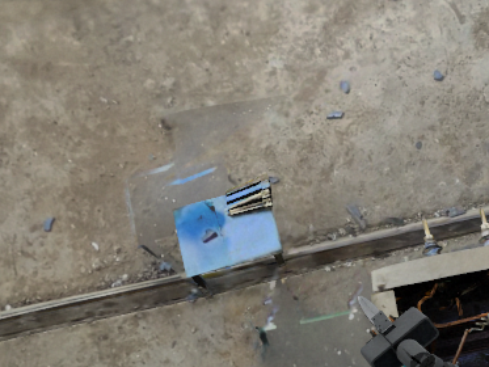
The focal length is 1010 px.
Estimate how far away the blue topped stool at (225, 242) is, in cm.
258.6
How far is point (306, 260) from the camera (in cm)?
276.6
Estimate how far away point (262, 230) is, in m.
2.60
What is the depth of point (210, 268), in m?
2.57
